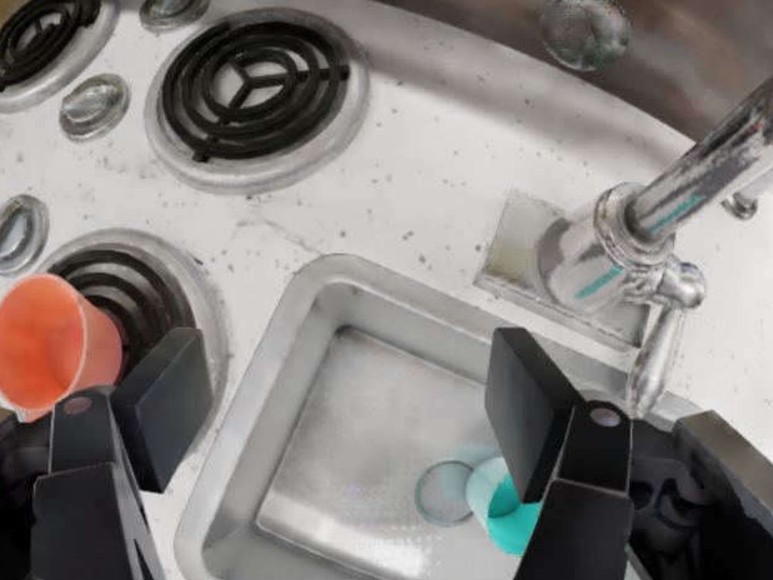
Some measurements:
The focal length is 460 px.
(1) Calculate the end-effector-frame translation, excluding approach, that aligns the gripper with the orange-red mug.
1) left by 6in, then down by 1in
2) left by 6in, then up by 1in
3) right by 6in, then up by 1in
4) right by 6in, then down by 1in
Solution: 1
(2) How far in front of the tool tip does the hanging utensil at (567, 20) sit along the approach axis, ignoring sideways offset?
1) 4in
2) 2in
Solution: 1
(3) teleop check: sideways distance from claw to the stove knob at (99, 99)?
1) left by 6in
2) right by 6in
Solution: 1
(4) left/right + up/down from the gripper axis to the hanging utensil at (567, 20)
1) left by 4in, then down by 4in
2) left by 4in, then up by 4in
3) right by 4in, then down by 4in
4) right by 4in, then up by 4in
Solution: 4
